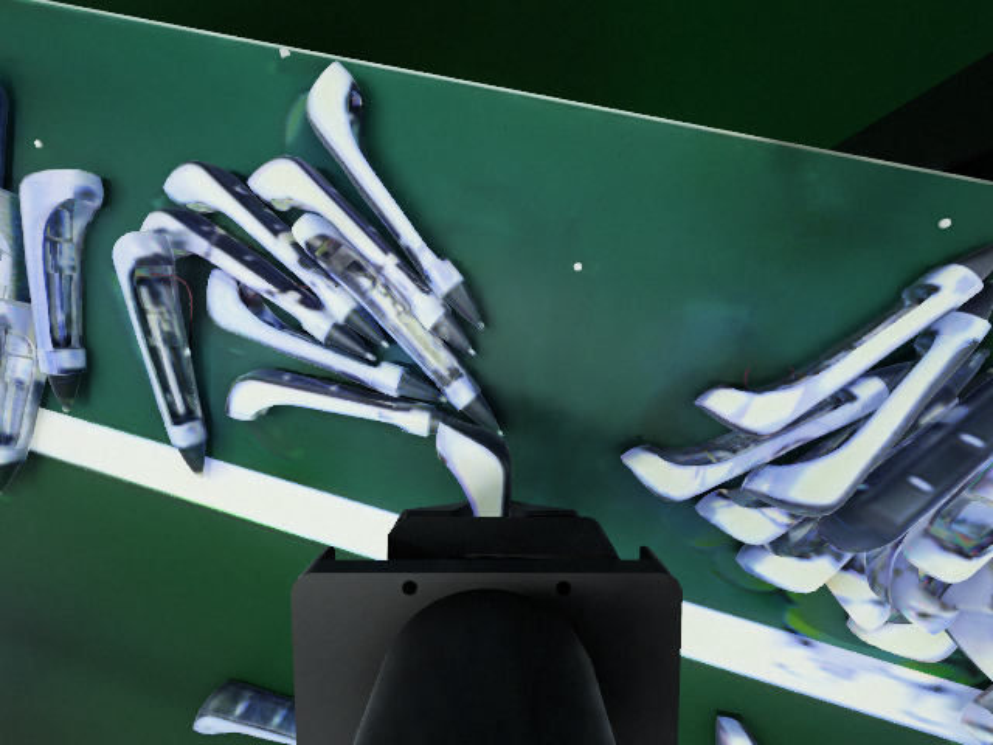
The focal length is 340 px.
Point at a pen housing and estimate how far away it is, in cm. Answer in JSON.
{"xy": [486, 471], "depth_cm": 16.1}
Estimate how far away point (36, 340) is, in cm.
25.3
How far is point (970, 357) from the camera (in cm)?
19.5
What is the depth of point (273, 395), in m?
0.233
